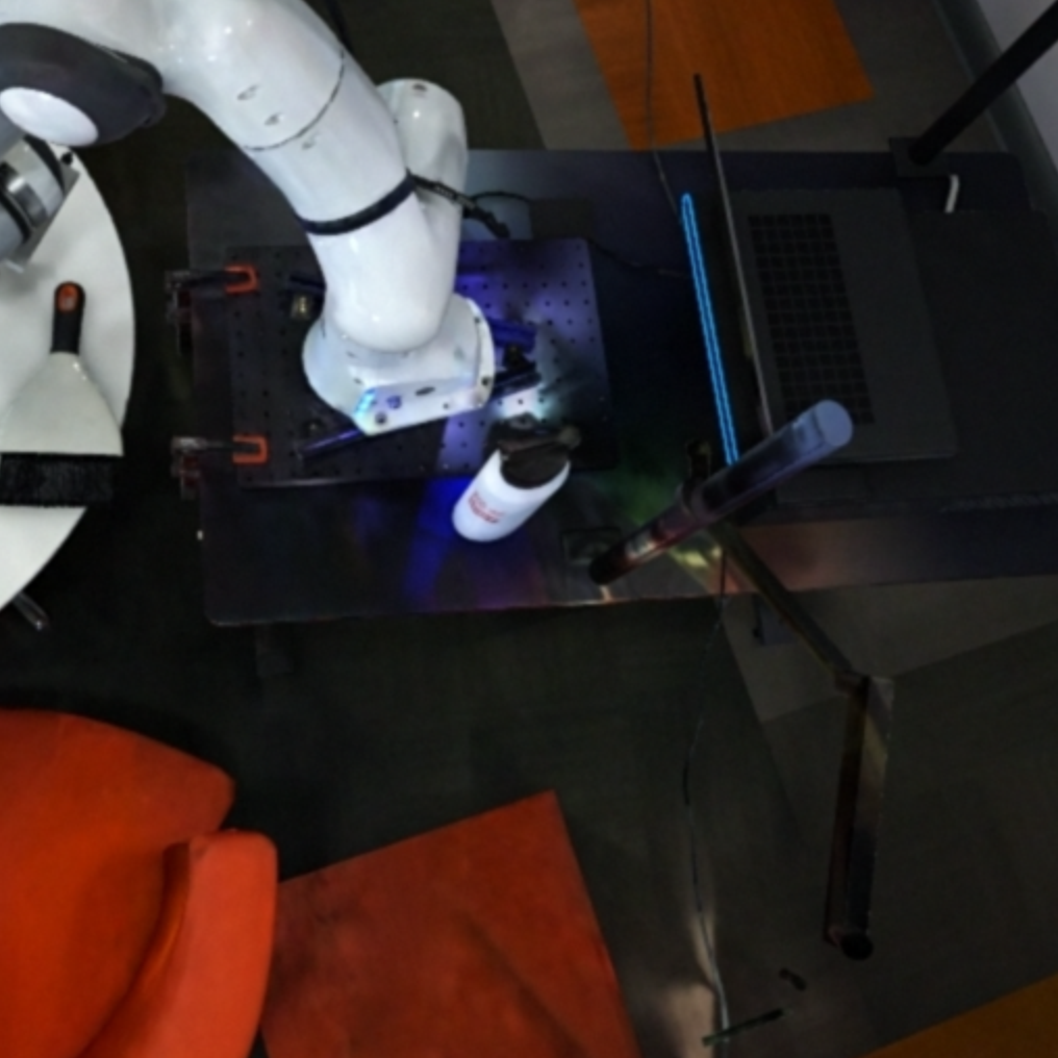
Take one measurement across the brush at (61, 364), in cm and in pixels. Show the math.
Physical span ≈ 28.2 cm
Endpoints: (56, 508), (64, 283)
Apparent span = sqrt((64 - 56)^2 + (508 - 283)^2) = 225 px
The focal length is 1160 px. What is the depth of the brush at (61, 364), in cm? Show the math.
Distance = focal length * physical span / apparent span = 1160 * 28.2 / 225 = 145.4 cm
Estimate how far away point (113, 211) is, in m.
2.294
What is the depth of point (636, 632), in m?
2.237
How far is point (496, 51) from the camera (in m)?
2.525
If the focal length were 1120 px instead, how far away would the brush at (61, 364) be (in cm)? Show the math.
Distance = focal length * physical span / apparent span = 1120 * 28.2 / 225 = 140.4 cm
